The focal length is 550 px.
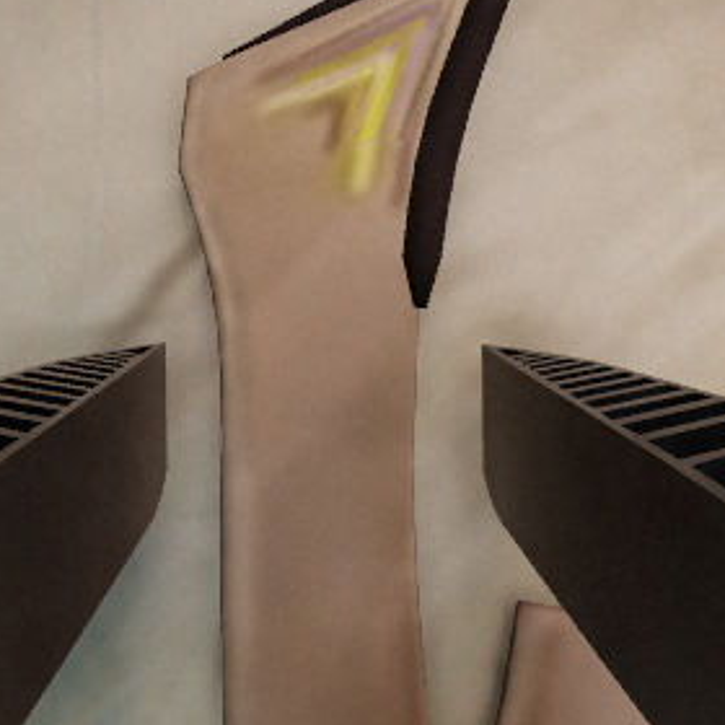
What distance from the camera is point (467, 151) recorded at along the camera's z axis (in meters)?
0.104

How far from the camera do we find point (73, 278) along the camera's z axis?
104 mm

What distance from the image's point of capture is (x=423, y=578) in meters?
0.129

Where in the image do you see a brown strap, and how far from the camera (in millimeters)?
(335, 614), 126 millimeters

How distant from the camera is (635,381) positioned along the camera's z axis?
84 millimetres

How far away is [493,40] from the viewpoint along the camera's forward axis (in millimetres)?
96

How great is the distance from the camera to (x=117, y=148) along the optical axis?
3.84 inches

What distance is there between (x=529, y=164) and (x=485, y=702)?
108mm

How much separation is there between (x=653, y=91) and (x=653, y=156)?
1.3 centimetres

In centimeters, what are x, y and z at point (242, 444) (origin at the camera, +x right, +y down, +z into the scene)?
(-2.5, 1.1, 11.4)

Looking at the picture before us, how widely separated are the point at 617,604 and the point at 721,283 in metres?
0.076

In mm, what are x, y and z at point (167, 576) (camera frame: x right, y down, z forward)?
(-41, 37, 124)

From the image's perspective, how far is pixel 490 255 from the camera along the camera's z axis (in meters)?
0.111

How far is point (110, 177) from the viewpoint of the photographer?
99 millimetres
